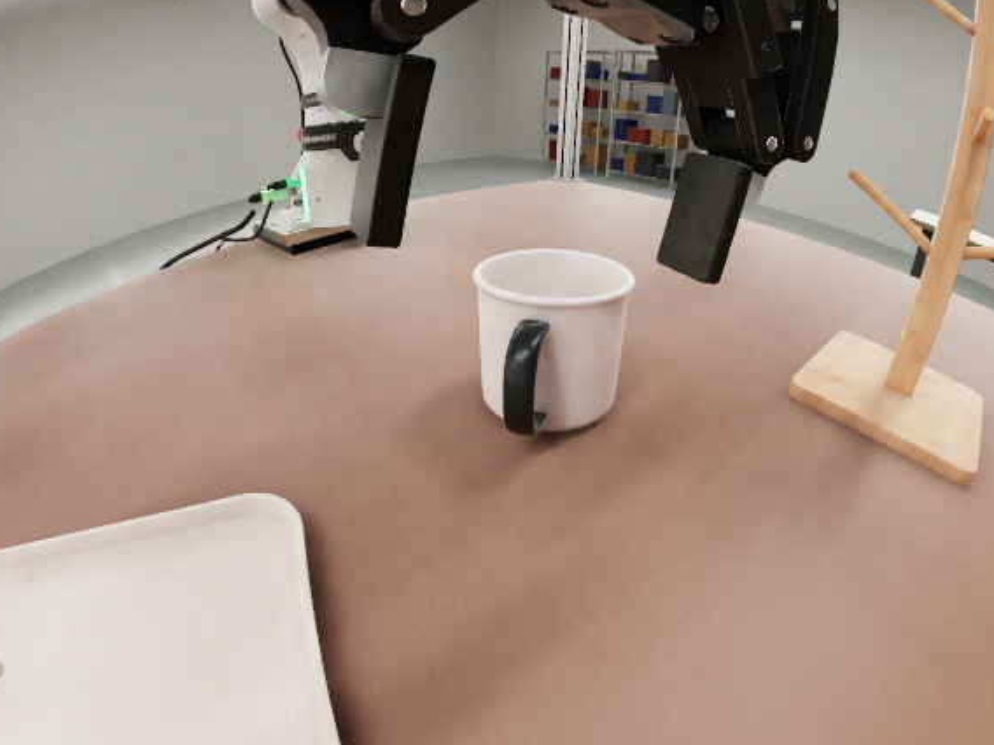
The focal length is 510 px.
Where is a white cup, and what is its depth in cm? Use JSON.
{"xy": [543, 313], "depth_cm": 26.1}
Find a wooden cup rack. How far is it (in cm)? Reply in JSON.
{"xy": [930, 410], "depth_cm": 33.8}
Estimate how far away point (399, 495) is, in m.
0.258
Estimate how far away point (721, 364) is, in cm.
39.9
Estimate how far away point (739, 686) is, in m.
0.177
